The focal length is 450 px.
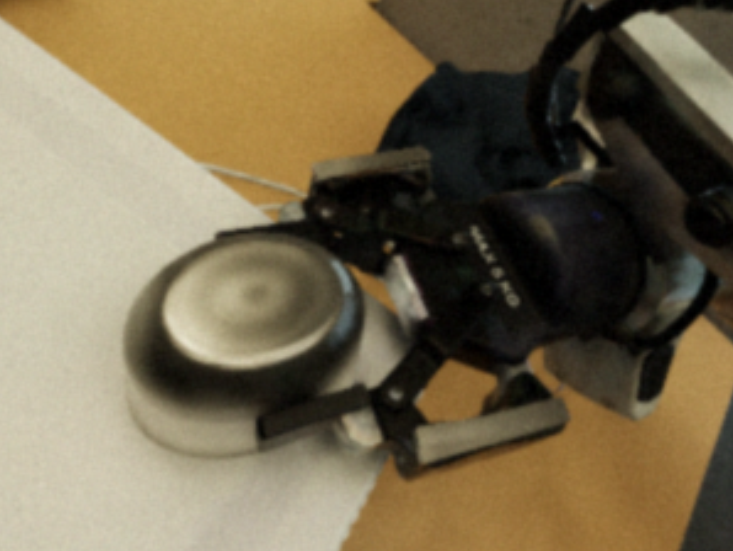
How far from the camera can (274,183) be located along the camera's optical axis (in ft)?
1.483

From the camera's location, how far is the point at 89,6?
1.691 ft

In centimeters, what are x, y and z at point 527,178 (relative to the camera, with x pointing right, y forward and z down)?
(16.0, 42.2, -9.6)

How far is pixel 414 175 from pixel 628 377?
147mm

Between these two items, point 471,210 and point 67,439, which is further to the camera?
point 471,210

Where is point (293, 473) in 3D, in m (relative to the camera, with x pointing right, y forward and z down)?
(-0.026, 0.173, 0.073)

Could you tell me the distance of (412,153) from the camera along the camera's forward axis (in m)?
0.211

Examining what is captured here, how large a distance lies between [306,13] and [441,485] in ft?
2.155

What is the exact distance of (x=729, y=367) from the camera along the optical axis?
0.528 metres

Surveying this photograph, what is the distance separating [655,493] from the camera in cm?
40.0

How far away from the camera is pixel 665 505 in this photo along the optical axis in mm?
397

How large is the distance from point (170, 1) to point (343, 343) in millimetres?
611

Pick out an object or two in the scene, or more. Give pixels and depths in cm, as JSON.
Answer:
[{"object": "metal container", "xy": [207, 399], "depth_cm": 13.1}]

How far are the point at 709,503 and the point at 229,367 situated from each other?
1.718 meters

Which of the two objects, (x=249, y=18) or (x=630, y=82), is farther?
(x=249, y=18)

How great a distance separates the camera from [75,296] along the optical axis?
0.187 meters

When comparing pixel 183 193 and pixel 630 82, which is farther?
pixel 183 193

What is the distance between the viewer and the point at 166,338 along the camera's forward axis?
12.8 cm
